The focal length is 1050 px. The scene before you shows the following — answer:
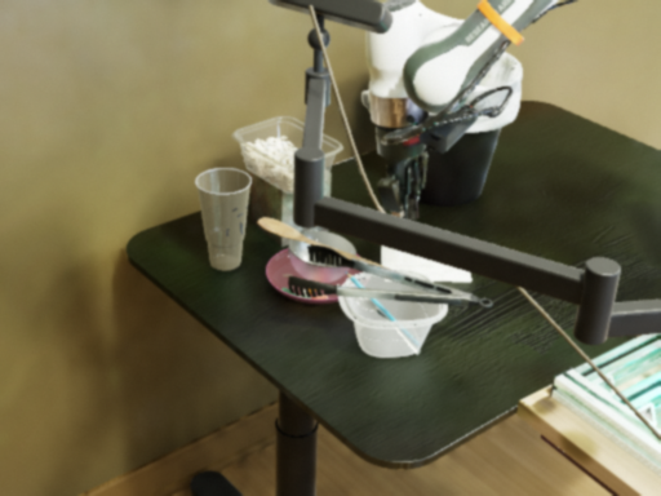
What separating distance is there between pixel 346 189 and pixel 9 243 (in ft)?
2.30

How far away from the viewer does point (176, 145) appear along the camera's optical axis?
2.02 m

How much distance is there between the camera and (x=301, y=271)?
1848mm

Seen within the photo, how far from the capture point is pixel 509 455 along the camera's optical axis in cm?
255.1

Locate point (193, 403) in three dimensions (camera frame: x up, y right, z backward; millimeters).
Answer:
(-348, -308, -2356)

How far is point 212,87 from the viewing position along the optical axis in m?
2.01

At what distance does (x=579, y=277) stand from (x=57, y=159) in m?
1.15

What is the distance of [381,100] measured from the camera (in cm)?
155.9

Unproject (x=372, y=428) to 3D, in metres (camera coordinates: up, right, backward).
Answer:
(-0.268, 0.063, -1.569)

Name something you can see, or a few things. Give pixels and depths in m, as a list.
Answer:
- clear plastic cup [229,226]: 1.859 m

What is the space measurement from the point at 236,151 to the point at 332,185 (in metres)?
0.23

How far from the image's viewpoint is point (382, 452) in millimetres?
1524

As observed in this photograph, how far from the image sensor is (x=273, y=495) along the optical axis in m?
2.41

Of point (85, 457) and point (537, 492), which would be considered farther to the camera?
point (537, 492)

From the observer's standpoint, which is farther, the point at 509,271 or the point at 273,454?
the point at 273,454

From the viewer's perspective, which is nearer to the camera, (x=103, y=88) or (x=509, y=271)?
(x=509, y=271)

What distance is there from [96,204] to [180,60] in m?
0.31

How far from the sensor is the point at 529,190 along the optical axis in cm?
222.9
